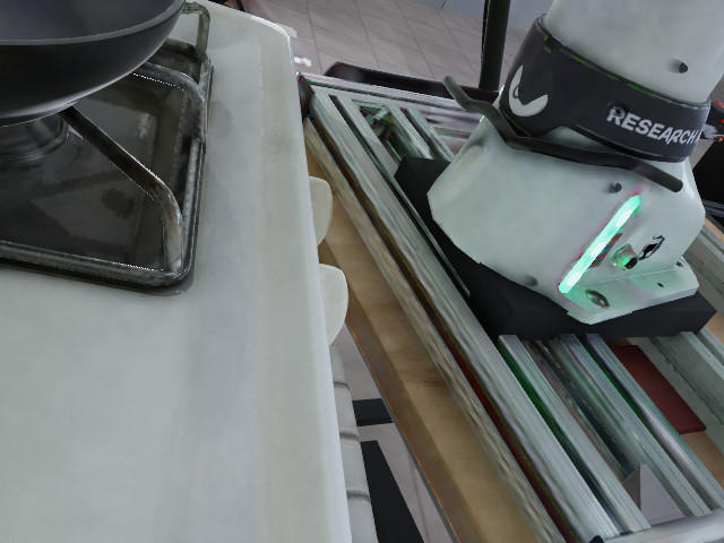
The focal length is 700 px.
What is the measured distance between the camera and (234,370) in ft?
0.778

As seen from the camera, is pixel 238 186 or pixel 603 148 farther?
pixel 603 148

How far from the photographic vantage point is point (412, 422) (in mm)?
424

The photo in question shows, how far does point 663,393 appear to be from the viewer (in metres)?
0.528

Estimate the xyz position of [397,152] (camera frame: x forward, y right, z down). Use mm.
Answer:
(657, 33, -111)

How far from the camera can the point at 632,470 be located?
0.431m

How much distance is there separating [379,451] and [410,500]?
144 millimetres

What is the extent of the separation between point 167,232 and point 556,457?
0.241 meters

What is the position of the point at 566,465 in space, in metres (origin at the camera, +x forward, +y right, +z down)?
(0.375, 0.109, 0.103)

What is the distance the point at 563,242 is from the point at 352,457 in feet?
0.608

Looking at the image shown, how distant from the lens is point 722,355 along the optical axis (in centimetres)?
53.2

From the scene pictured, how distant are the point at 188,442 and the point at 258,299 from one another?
6.6cm

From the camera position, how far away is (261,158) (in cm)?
34.3

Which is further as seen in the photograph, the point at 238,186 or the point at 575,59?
the point at 575,59

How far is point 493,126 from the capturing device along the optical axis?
0.440 metres

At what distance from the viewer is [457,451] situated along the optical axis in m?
0.409

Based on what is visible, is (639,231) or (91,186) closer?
(91,186)

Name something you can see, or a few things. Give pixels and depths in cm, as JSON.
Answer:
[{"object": "burner grate", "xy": [174, 253], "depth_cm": 25.8}]
